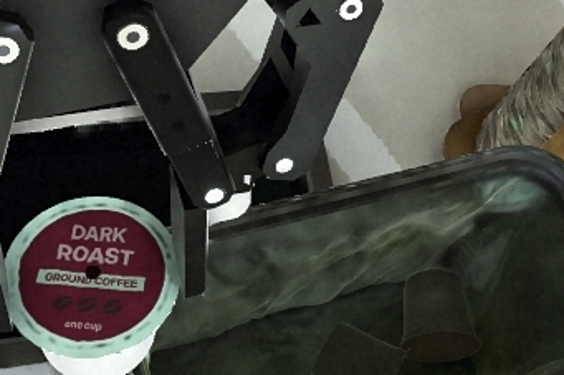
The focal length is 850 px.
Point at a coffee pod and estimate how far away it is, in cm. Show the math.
Position in the image: (113, 250)
Edges: (33, 343), (157, 219)
Size in pixels = √((157 - 33)² + (343 - 219)²) = 175 px
Real size ≈ 5.0 cm
Distance = focal length × real size / size in pixels = 850 × 5.0 / 175 = 24.3 cm
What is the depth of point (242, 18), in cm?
69.9
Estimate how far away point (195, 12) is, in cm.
18.2
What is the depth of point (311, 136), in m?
0.212
